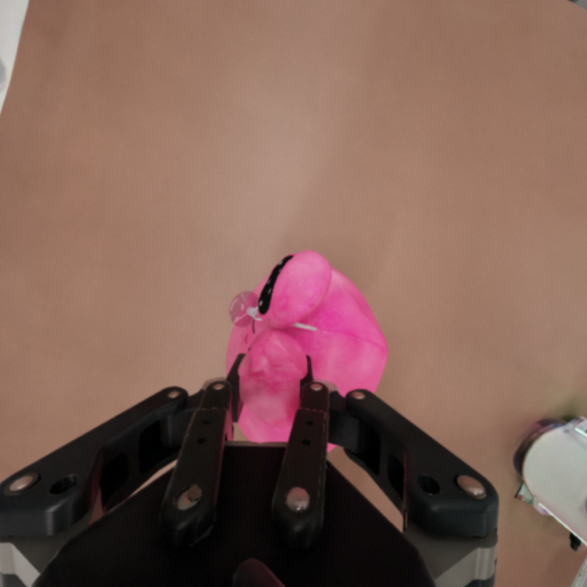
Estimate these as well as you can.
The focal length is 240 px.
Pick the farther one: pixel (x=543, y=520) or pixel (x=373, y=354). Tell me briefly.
Comparing pixel (x=373, y=354) and pixel (x=543, y=520), the more distant object is pixel (x=543, y=520).
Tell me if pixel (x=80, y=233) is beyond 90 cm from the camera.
No.
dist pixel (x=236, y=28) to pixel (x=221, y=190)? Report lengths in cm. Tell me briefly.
Pixel (x=236, y=28) and pixel (x=221, y=190) sit about 22.6 cm from each other.
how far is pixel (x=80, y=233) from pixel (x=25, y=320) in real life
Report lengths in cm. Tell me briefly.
A straight line from pixel (x=25, y=320) to pixel (x=80, y=233) would be 16.0 cm long.
